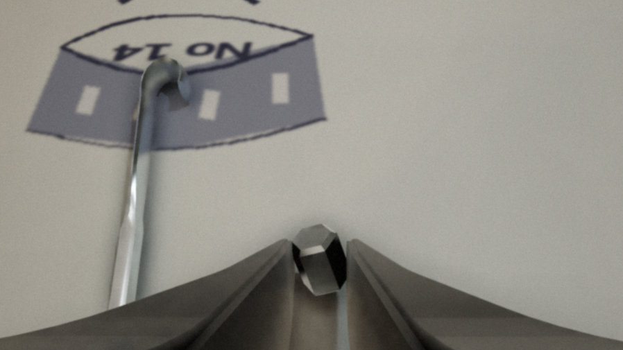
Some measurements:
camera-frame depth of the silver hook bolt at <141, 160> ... 0.12 m.
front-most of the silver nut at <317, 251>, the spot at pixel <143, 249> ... The silver nut at <317, 251>.
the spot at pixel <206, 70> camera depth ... 0.15 m.
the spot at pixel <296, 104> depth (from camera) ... 0.14 m.
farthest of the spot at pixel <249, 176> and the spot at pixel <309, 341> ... The spot at pixel <249, 176>.
